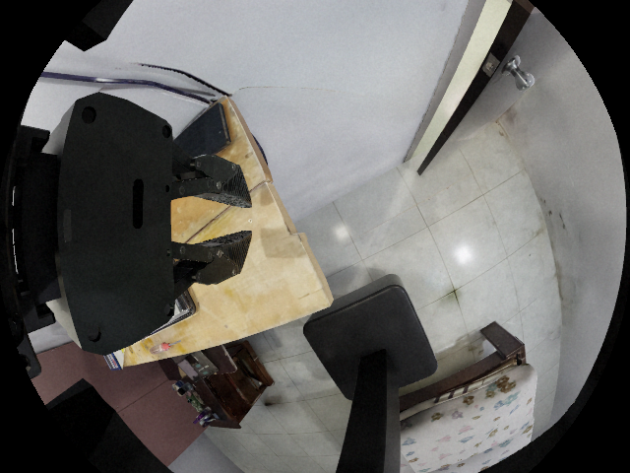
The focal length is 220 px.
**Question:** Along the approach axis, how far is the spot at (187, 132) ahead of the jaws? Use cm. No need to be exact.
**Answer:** ~2 centimetres

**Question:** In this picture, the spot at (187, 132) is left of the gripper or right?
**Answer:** left

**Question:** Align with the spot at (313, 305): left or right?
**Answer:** right

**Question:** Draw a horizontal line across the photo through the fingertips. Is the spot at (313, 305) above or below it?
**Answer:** below

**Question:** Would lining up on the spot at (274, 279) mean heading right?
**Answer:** yes

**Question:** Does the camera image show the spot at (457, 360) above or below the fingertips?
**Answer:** below

